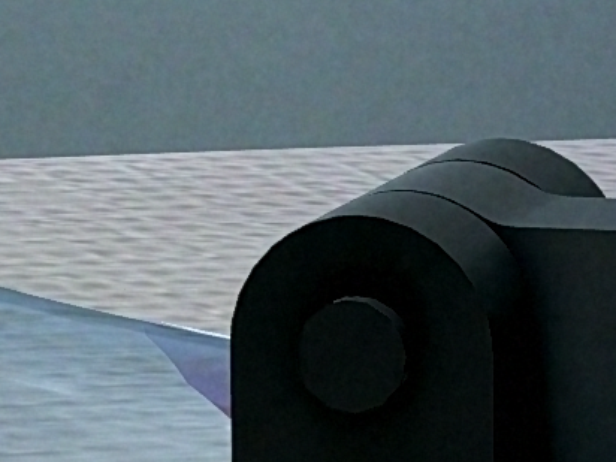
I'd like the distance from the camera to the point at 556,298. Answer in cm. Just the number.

26.7

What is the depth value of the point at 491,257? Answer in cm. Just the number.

26.4

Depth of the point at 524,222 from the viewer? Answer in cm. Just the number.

26.8

